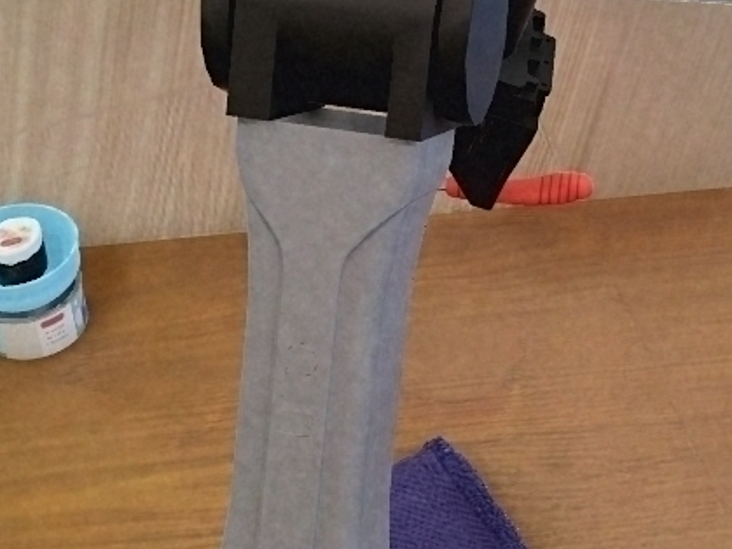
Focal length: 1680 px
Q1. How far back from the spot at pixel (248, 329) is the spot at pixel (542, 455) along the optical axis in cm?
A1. Seen from the camera, the spot at pixel (542, 455) lies further off than the spot at pixel (248, 329) by about 35.9 cm.

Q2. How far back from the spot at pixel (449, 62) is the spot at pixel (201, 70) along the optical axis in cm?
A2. Seen from the camera, the spot at pixel (201, 70) lies further off than the spot at pixel (449, 62) by about 47.5 cm.

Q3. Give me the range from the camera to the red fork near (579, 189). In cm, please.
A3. Along the camera's viewing axis, the red fork near (579, 189) is 90.1 cm out.

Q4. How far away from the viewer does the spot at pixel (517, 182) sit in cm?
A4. The camera depth at the spot at pixel (517, 182) is 91.6 cm.

